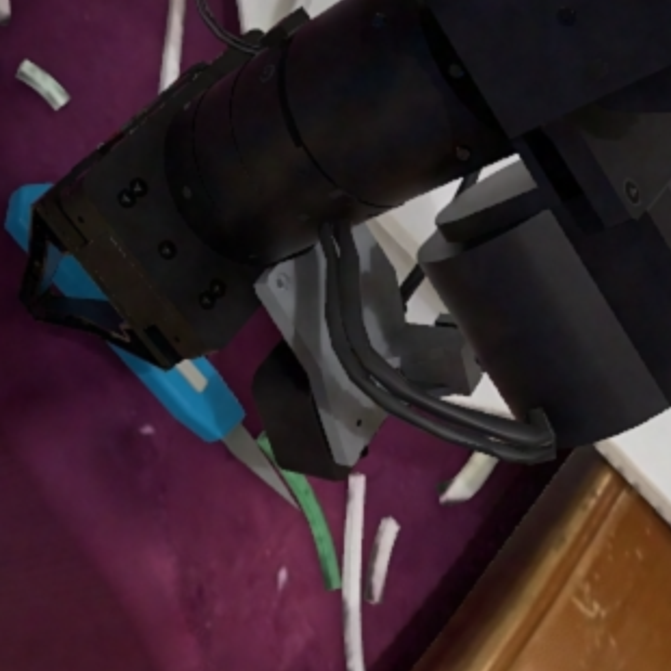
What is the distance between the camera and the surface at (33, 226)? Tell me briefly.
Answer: Roughly 35.5 centimeters from the viewpoint.
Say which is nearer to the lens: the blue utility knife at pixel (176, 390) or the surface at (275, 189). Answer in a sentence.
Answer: The nearer one is the surface at (275, 189).
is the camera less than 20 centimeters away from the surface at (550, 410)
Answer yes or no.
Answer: no
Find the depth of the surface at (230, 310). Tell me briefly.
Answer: About 34.2 centimeters from the camera.
